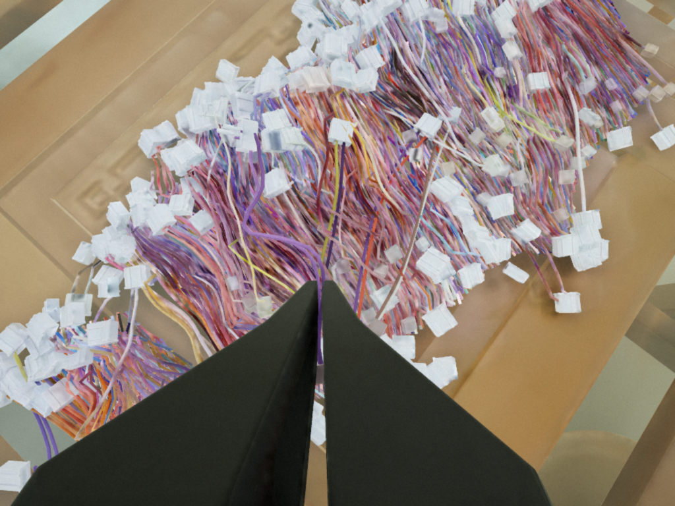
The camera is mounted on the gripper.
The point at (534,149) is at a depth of 16.8 centimetres.
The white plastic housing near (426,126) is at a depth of 15.7 centimetres.
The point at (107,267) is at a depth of 15.3 centimetres.
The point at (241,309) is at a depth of 15.1 centimetres.
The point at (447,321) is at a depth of 14.2 centimetres.
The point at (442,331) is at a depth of 14.2 centimetres.
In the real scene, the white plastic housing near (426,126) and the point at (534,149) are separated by 5.7 centimetres, point to point.
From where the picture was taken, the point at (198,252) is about 15.4 centimetres away.
